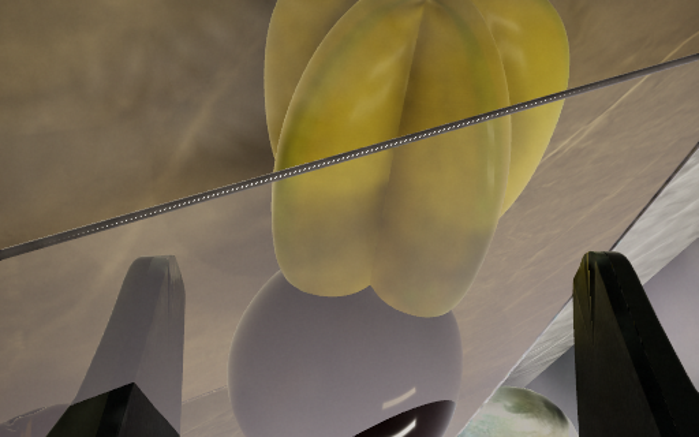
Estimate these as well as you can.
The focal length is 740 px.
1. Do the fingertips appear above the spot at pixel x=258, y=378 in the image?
Yep.
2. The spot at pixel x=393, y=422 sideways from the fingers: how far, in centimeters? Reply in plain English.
0.5 cm right to line up with the spot at pixel x=393, y=422.
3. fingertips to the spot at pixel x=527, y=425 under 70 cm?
yep
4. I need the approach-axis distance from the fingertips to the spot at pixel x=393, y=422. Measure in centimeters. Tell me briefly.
The spot at pixel x=393, y=422: 1.5 cm.
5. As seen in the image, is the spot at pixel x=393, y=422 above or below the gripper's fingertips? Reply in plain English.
In the image, the spot at pixel x=393, y=422 is below the gripper's fingertips.
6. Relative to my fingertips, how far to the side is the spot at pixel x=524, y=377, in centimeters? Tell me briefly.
From here, 12.3 cm right.
